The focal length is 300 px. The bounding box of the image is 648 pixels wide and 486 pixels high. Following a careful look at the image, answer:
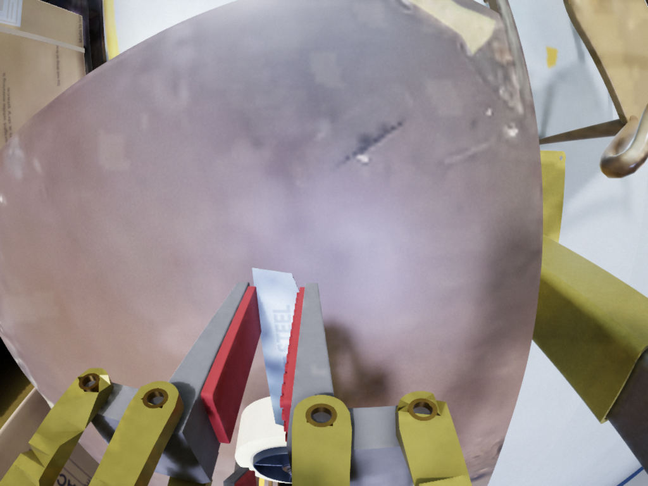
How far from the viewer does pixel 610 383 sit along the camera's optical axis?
0.781ft

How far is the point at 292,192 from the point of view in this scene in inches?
8.40

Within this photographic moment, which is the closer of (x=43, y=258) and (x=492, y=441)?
(x=43, y=258)

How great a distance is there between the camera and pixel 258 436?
0.700 feet

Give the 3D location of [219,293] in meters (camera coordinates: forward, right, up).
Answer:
(0.240, -0.087, -0.042)

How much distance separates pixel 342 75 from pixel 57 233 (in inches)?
11.75

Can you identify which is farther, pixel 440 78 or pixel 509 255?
pixel 509 255

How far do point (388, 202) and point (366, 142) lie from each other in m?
0.046

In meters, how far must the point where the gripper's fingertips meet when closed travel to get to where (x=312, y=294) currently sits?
0.019

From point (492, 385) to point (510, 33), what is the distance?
0.353 metres

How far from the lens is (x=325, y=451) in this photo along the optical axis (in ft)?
0.141

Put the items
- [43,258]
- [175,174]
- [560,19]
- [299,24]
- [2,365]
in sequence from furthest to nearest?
[560,19]
[2,365]
[43,258]
[175,174]
[299,24]

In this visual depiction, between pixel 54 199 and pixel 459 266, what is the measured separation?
0.378m

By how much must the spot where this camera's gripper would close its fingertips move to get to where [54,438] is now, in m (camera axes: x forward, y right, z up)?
(-0.080, -0.036, -0.012)

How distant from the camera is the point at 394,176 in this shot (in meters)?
0.210

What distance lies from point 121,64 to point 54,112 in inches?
3.52

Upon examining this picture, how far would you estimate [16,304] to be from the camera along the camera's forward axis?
9.89 inches

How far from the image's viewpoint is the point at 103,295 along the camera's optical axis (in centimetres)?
24.2

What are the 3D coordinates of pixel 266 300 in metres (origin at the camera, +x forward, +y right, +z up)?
(0.114, -0.022, -0.022)

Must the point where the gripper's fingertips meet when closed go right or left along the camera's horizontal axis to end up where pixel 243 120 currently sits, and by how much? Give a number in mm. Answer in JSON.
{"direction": "left", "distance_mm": 38}

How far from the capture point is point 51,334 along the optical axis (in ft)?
0.866

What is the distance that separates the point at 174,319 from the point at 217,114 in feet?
0.595

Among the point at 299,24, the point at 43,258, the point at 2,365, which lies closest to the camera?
the point at 299,24

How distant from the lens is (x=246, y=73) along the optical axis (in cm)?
18.5

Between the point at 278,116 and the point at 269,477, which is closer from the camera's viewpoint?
the point at 278,116

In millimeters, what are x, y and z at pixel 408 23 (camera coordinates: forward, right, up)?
(172, 60, 157)

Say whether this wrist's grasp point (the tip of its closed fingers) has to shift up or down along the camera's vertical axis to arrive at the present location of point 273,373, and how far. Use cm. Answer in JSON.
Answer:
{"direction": "down", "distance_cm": 3.2}
